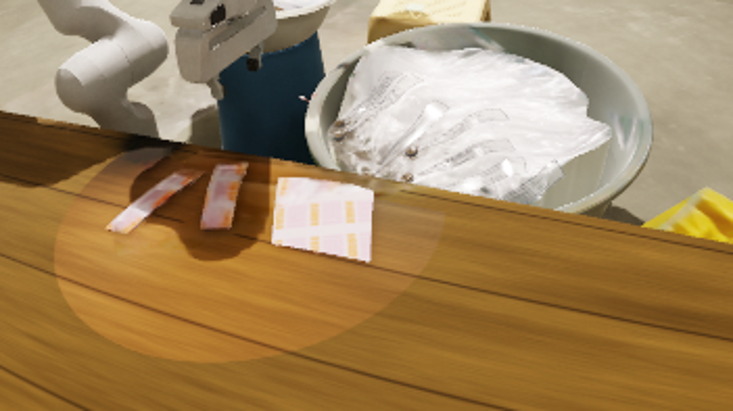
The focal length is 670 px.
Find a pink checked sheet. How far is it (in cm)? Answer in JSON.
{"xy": [347, 213], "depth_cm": 78.5}
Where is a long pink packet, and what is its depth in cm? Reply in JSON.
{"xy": [220, 178], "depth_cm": 85.3}
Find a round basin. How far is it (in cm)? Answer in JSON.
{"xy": [295, 32], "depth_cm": 123.8}
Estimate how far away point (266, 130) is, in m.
1.35
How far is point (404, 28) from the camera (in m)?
1.64
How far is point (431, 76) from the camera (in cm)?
126.1
